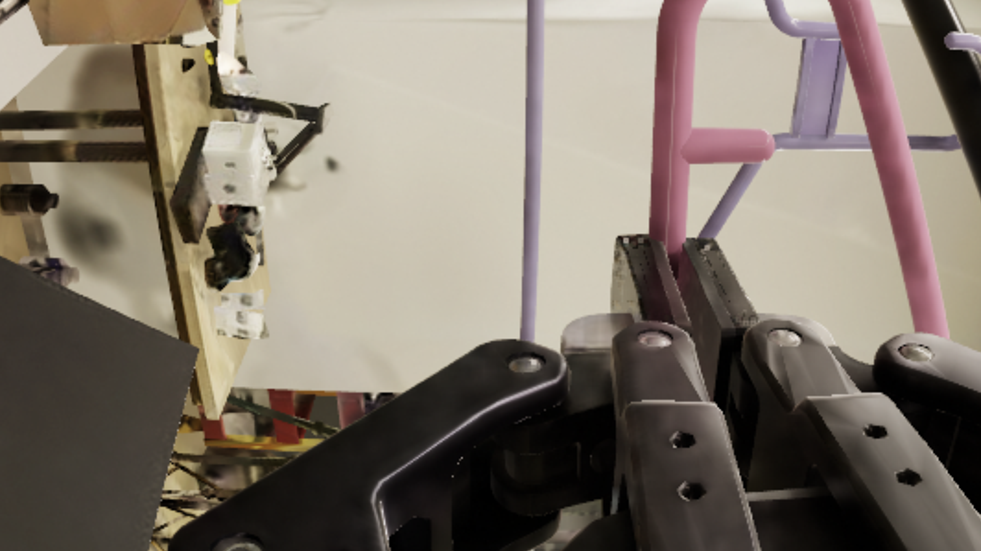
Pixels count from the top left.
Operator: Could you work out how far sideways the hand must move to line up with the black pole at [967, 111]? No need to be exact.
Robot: Right 16 cm.
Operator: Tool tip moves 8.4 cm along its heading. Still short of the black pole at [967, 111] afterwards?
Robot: Yes.
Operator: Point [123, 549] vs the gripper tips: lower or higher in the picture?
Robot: Lower.
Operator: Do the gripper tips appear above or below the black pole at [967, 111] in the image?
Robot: Below.
